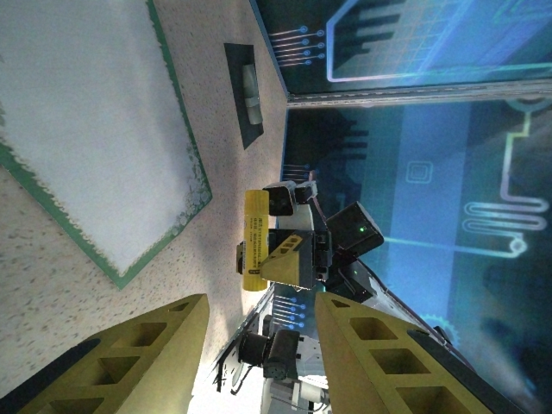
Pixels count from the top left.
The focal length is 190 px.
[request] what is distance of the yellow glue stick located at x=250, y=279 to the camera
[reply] 18 centimeters
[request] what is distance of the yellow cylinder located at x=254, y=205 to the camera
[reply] 19 centimeters
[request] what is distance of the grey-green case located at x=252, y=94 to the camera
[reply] 38 centimeters
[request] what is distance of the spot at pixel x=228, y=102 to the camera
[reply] 34 centimeters
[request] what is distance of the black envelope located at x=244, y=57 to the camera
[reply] 37 centimeters
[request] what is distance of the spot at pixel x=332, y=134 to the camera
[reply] 75 centimeters
